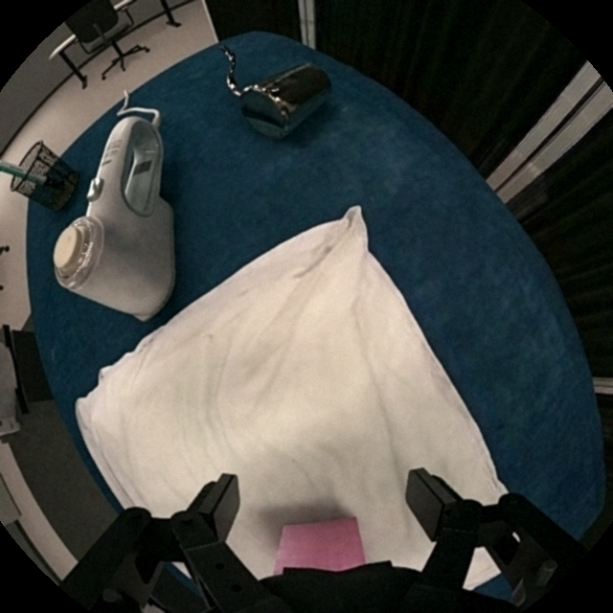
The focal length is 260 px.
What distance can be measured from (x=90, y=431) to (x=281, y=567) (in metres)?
0.257

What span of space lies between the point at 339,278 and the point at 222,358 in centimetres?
12.1

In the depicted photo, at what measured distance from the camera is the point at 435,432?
192 mm

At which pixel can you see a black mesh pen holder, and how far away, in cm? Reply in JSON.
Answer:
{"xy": [60, 204], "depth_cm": 25.8}

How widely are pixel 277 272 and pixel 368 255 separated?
0.081 meters

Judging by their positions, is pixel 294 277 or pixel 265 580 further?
pixel 294 277

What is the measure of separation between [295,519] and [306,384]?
0.139 m

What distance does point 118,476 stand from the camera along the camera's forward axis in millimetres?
194

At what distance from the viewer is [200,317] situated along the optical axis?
217mm

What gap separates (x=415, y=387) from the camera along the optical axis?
199 mm

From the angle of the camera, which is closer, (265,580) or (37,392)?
(265,580)

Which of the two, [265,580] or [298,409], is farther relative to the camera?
[298,409]

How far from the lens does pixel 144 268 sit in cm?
18.2

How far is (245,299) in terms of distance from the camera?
21.8 cm

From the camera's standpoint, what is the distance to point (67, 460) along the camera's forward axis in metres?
0.877

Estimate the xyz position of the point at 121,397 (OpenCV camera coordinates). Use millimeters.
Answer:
(-194, 95, 210)

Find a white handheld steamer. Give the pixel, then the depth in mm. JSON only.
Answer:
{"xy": [130, 250], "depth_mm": 166}

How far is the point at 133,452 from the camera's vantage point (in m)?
0.199

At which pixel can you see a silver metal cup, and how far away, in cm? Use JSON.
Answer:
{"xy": [262, 102], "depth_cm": 19.5}

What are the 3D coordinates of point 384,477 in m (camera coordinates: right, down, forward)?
(0.070, 0.153, 0.188)
